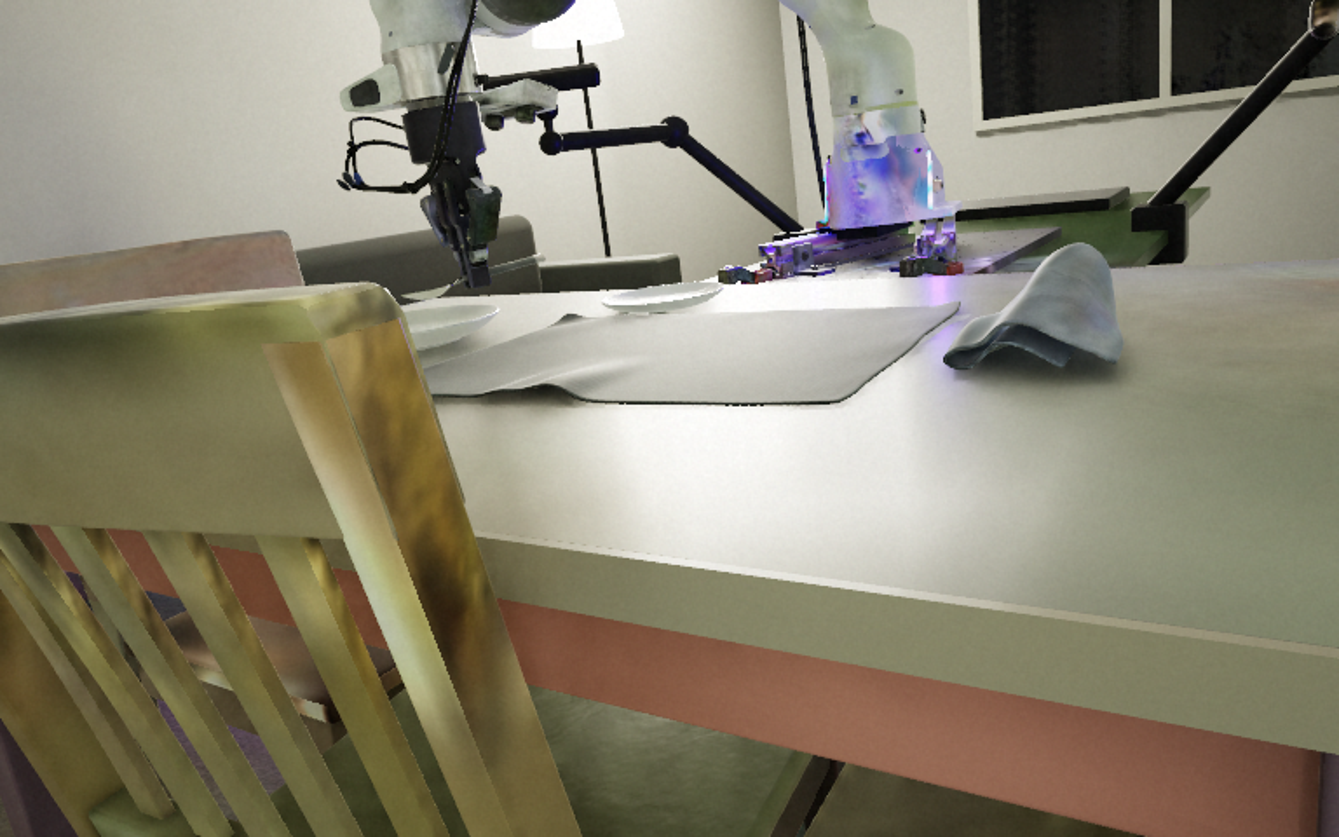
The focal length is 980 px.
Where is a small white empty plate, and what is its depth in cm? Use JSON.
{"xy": [630, 299], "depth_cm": 113.6}
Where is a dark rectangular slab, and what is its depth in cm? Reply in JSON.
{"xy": [1057, 206], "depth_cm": 180.5}
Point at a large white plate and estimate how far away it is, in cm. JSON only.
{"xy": [443, 318], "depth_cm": 112.1}
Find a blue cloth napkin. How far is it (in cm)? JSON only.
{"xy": [1059, 307], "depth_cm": 59.6}
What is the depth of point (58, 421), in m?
0.388
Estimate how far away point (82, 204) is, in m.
2.468
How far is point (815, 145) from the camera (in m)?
1.476
